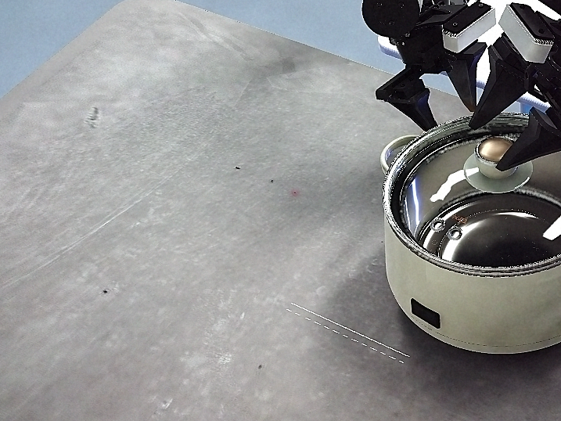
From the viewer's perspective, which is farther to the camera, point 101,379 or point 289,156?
point 289,156

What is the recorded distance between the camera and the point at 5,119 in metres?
1.945

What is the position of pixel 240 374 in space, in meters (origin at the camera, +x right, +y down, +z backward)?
(-0.042, 0.173, -1.571)

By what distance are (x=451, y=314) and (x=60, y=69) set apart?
29.78 inches

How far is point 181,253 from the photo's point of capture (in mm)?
1717

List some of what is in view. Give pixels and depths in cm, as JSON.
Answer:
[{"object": "grey-green pot", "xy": [526, 303], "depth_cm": 146.4}]

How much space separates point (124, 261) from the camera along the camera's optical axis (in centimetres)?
171.9

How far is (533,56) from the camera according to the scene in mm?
1367

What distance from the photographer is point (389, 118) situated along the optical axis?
1.844m

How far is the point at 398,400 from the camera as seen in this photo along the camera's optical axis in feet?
4.979

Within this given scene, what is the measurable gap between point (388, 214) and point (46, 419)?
1.373 feet

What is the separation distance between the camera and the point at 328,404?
152.5 cm

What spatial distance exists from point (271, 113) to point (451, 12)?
0.334 metres

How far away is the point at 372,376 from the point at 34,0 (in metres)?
2.177

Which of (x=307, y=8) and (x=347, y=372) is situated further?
(x=307, y=8)

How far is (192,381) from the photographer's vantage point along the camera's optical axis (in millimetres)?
1573

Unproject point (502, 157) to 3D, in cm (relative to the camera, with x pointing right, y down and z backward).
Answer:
(21.7, -5.2, -145.1)

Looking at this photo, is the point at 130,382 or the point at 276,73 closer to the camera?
the point at 130,382
